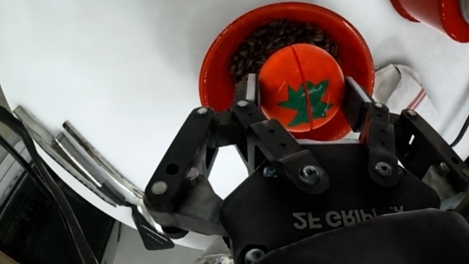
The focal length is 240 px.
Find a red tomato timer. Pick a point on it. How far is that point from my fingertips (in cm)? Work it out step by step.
Where the fingertips would meet: pixel (298, 84), depth ≈ 16.7 cm
Red tomato timer: pixel (293, 79), depth ≈ 13.4 cm
Forward = object depth - fingertip depth = 13.4 - 16.7 = -3.3 cm
Right of the fingertips ≈ -0.9 cm
Down from the fingertips ≈ 0.1 cm
Distance = √(forward² + right² + down²) = √((-3.3)² + (-0.9)² + 0.1²) = 3.4 cm
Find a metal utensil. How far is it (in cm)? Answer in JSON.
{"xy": [116, 176], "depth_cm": 37.1}
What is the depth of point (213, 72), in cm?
22.2
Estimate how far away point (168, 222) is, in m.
0.08
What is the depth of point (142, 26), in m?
0.23
